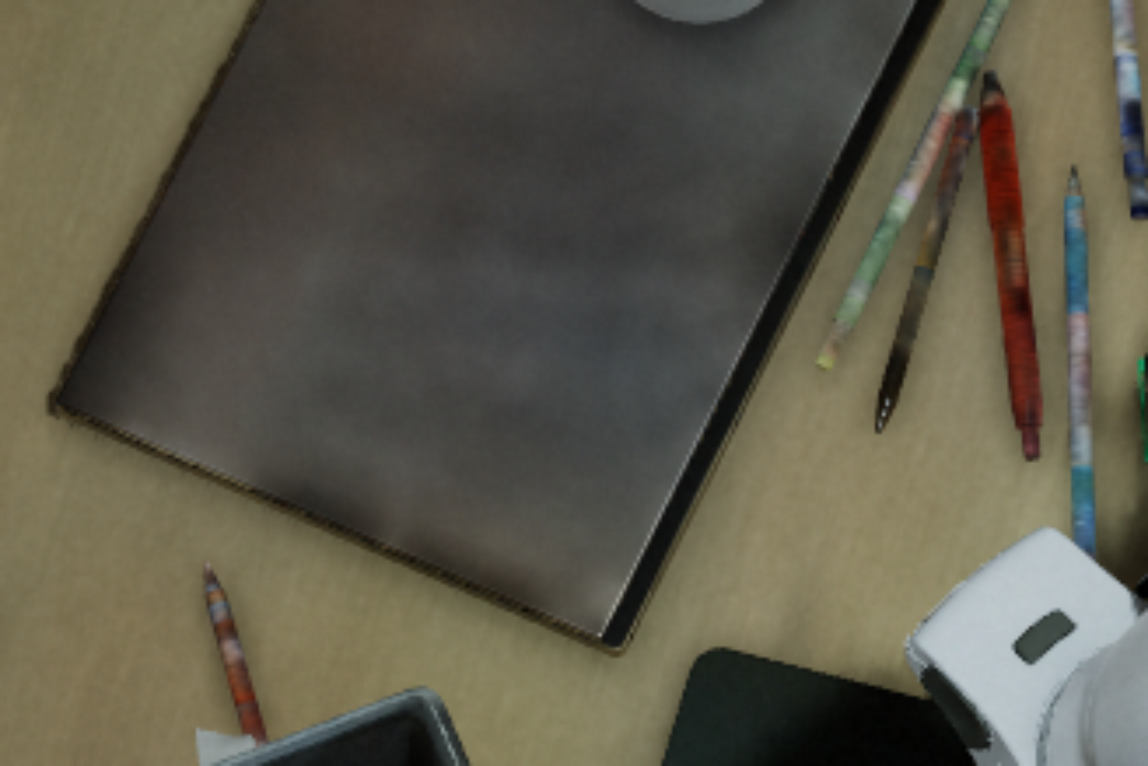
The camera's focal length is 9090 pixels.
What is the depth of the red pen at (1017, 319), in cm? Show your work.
Physical span ≈ 15.4 cm
Endpoints: (989, 70), (1033, 460)
Span in the image = sqrt((1033 - 989)^2 + (460 - 70)^2) = 392 px
Distance from the camera = focal length * physical span / span in the image = 9090 * 15.4 / 392 = 357.1 cm
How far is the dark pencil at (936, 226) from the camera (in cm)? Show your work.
Physical span ≈ 13.2 cm
Endpoints: (877, 433), (971, 105)
Span in the image = sqrt((971 - 877)^2 + (433 - 105)^2) = 341 px
Distance from the camera = focal length * physical span / span in the image = 9090 * 13.2 / 341 = 351.9 cm
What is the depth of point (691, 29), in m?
3.395
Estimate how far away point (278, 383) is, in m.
3.345
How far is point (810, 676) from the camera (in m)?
3.320
